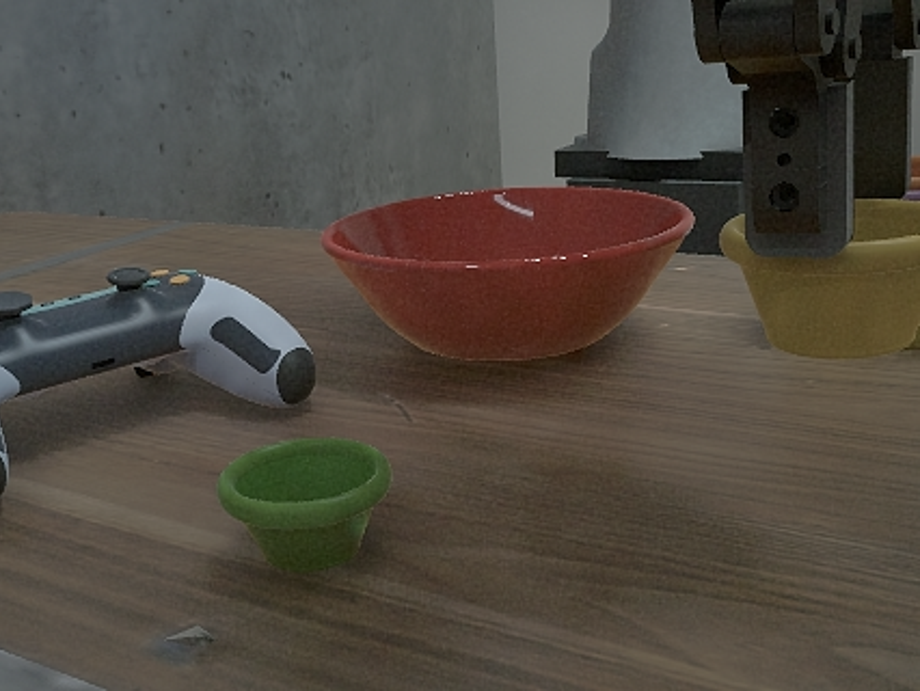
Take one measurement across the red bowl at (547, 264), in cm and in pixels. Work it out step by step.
Actual span ~ 13.0 cm
Opposite edges: (343, 274), (660, 274)
Span in pixels = 660 - 343 = 317 px
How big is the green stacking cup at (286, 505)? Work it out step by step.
Actual span ~ 4.2 cm
Opposite edges: (222, 505), (373, 505)
Span in pixels = 373 - 222 = 151 px
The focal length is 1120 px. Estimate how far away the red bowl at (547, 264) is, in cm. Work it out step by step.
Depth = focal length * actual span / span in pixels = 1120 * 13.0 / 317 = 45.9 cm
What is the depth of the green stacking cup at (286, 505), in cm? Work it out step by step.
Depth = focal length * actual span / span in pixels = 1120 * 4.2 / 151 = 31.2 cm
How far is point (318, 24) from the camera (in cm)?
132.0
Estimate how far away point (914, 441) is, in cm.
37.1
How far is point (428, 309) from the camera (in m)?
0.453
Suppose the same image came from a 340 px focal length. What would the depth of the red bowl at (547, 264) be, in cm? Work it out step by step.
Depth = focal length * actual span / span in pixels = 340 * 13.0 / 317 = 13.9 cm
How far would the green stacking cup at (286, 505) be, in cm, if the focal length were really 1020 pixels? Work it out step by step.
Depth = focal length * actual span / span in pixels = 1020 * 4.2 / 151 = 28.4 cm
